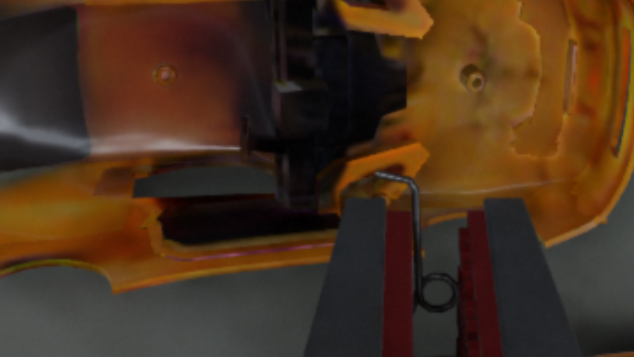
Find which of the orange toy car shell at (x=98, y=103) and the dark metal ring at (x=420, y=286) lies farther from the camera. the orange toy car shell
distance from camera to the surface at (x=290, y=317) in inches? No need to be exact. 10 inches
How far is the surface at (x=194, y=334) from where the picture was taken in inches? No need to be exact. 10 inches
Depth to the surface at (x=560, y=214), please. Answer in inches. No need to be exact. 9 inches
what depth is the surface at (x=336, y=155) at
Answer in inches. No need to be exact. 9 inches
How far is the orange toy car shell at (x=98, y=103) to the dark metal ring at (x=420, y=286) in inches? No need to be exact. 4 inches
